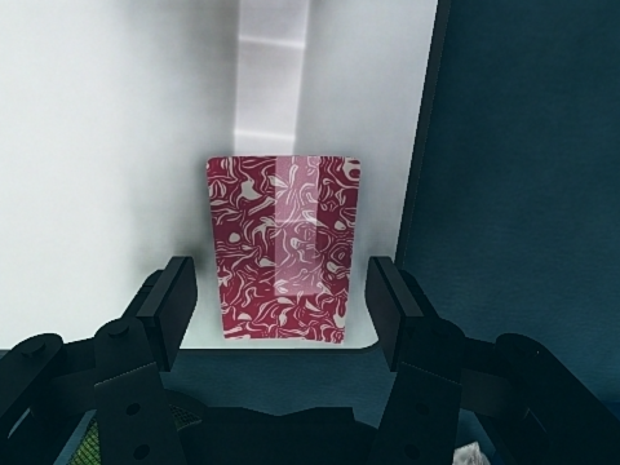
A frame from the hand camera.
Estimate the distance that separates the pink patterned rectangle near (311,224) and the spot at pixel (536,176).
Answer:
Around 9.2 cm, point to point.
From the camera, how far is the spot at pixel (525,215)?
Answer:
I'd say 14.9 cm.
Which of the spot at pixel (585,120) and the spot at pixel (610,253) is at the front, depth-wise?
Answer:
The spot at pixel (585,120) is nearer the lens.
